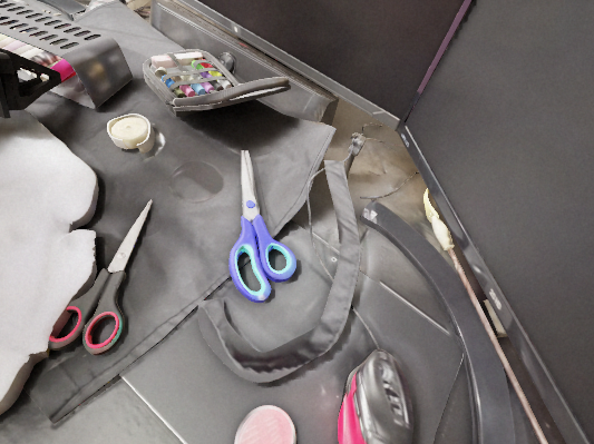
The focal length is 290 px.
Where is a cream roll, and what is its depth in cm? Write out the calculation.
Pixel: (132, 135)
Opposite edges: (114, 142), (151, 126)
Size in the image = √((151 − 114)² + (142 − 126)²) = 40 px
Real size ≈ 5.1 cm
Depth = focal length × real size / size in the image = 290 × 5.1 / 40 = 37.0 cm
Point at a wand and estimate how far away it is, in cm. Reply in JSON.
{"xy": [446, 242], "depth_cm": 41.6}
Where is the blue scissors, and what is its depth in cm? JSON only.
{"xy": [250, 207], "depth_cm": 37.7}
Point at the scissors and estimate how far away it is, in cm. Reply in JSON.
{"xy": [105, 297], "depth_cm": 29.8}
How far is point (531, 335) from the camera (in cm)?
25.5
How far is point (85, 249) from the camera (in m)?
0.319
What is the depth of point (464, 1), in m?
0.295
